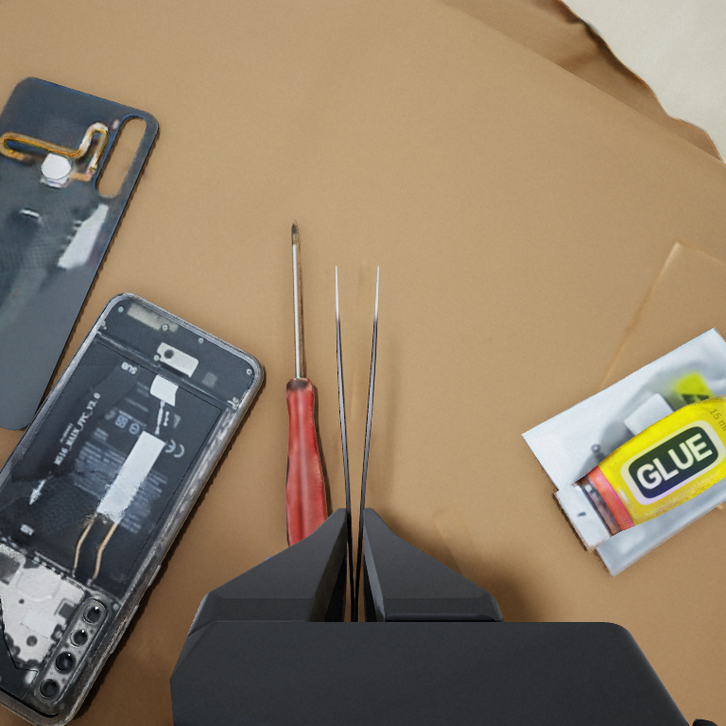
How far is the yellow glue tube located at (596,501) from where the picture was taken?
In camera coordinates, the yellow glue tube located at (596,501) has a depth of 8.1 in.
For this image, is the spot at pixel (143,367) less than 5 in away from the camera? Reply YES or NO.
NO.
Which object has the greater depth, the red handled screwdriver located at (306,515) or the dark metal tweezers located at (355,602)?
In terms of distance to the camera, between the red handled screwdriver located at (306,515) and the dark metal tweezers located at (355,602) the larger belongs to the red handled screwdriver.
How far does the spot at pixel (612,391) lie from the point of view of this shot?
The distance between the lens and the spot at pixel (612,391) is 8.6 in.
